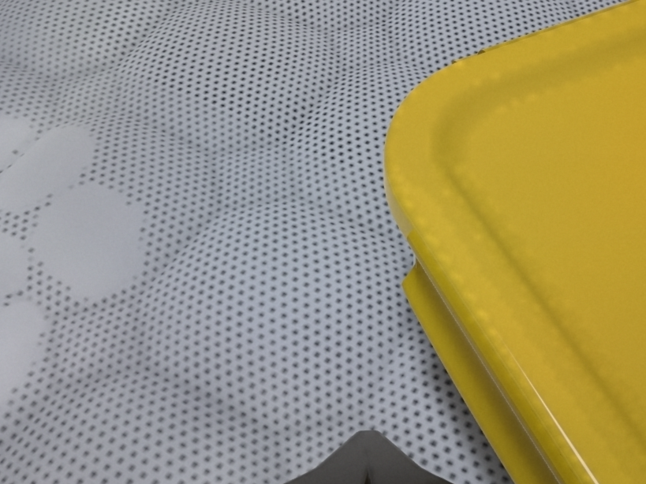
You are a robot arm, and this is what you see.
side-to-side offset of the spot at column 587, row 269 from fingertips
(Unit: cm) Right by 4.2 cm
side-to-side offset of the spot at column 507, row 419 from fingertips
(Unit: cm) Right by 2.7 cm
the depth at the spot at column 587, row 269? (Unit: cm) About 13.6 cm
